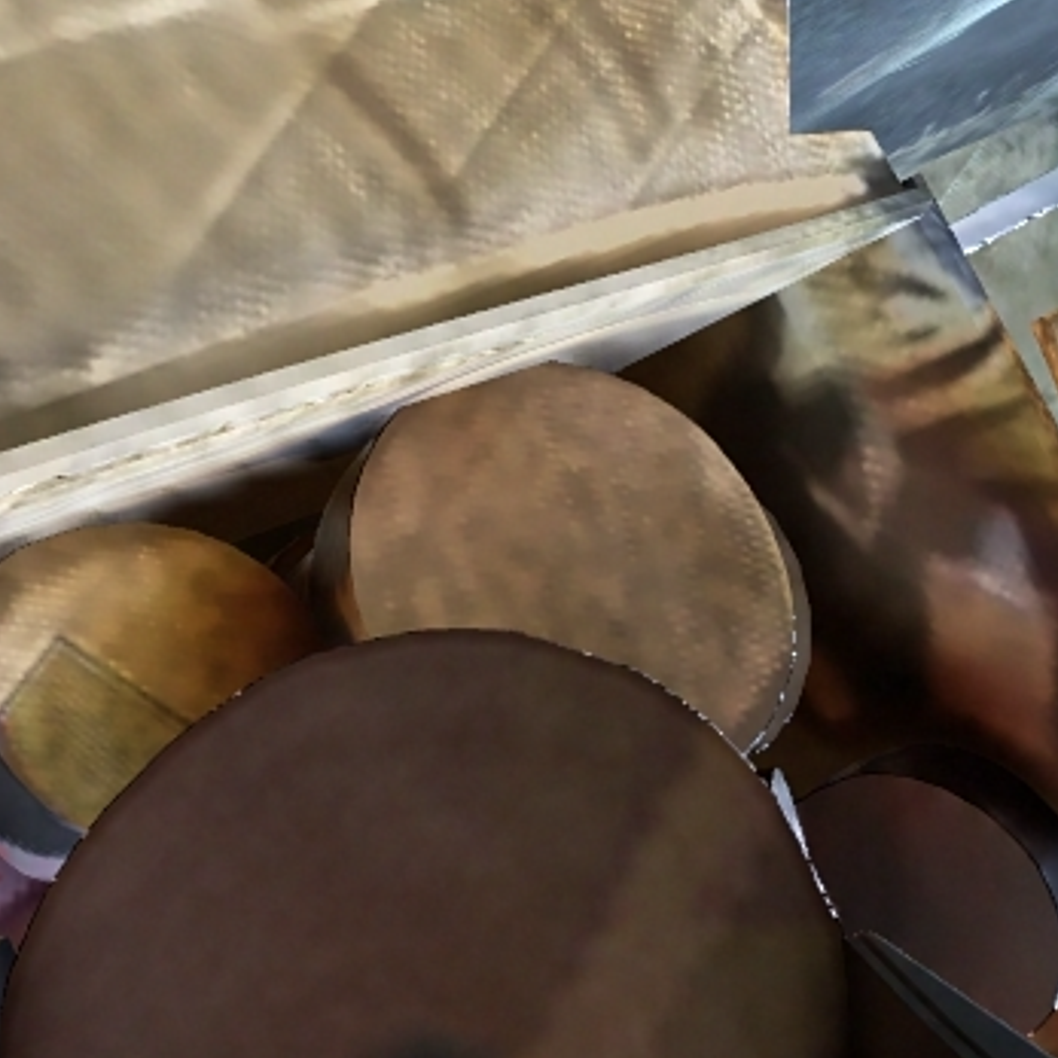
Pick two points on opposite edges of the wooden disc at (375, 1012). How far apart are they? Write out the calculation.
Real size ≈ 6.7 cm
Edge pixels: (0, 1012), (850, 1012)
Size in pixels = 850 - 0 = 850 px
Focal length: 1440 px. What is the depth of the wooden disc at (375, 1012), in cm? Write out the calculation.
Distance = focal length * real size / size in pixels = 1440 * 6.7 / 850 = 11.4 cm
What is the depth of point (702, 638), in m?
0.220
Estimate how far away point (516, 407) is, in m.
0.224
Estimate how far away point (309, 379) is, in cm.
17.2
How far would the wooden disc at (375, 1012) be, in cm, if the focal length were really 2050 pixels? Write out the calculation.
Distance = focal length * real size / size in pixels = 2050 * 6.7 / 850 = 16.2 cm
